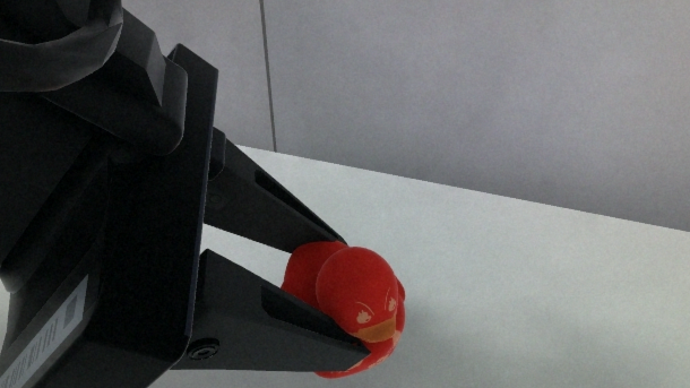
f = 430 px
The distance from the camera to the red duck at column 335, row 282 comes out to 129 mm.
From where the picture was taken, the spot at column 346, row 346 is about 128 mm away.
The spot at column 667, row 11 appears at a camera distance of 234 mm.
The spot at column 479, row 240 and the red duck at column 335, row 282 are 177 mm apart.
